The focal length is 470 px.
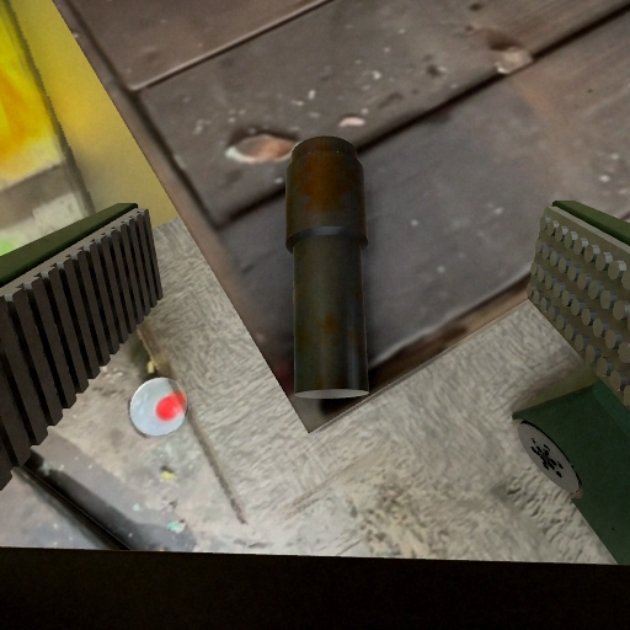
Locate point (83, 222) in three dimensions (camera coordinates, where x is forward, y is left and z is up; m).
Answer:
(0.090, 0.045, 0.018)

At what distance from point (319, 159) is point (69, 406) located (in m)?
0.14

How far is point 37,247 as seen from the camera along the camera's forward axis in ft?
0.25

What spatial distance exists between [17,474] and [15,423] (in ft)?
3.12

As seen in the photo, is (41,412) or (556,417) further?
(556,417)

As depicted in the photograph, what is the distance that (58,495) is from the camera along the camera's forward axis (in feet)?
2.73

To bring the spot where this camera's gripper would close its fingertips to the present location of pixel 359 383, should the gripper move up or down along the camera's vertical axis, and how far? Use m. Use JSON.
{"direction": "down", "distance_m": 0.045}

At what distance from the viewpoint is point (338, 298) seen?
17.1 centimetres

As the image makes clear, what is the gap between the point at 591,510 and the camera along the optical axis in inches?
27.71

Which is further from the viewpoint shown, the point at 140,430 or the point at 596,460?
the point at 140,430

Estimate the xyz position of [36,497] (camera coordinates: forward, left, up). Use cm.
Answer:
(81.5, 48.8, -32.0)

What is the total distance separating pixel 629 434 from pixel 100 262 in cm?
61.4

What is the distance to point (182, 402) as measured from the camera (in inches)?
34.41

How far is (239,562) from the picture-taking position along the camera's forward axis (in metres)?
0.03

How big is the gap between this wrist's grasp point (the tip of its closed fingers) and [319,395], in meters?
0.07

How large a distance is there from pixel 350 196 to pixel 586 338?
117 millimetres

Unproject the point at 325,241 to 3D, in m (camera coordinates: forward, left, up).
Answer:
(0.177, -0.004, 0.028)

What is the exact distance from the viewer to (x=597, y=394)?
546 mm

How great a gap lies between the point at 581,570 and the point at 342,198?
0.547 feet

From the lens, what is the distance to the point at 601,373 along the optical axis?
7.7 cm

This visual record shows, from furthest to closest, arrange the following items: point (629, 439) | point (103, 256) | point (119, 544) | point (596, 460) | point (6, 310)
point (119, 544), point (596, 460), point (629, 439), point (103, 256), point (6, 310)

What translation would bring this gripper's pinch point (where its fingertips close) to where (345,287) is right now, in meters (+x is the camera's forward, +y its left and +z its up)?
(0.053, -0.005, -0.010)

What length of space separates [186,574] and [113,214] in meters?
0.09

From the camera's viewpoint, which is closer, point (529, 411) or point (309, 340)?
point (309, 340)

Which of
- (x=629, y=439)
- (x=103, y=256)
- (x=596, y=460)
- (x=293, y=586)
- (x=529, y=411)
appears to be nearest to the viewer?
(x=293, y=586)

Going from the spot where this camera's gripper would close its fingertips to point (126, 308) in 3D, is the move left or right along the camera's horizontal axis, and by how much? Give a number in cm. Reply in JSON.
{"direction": "left", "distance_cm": 4.5}

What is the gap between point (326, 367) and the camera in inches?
6.45
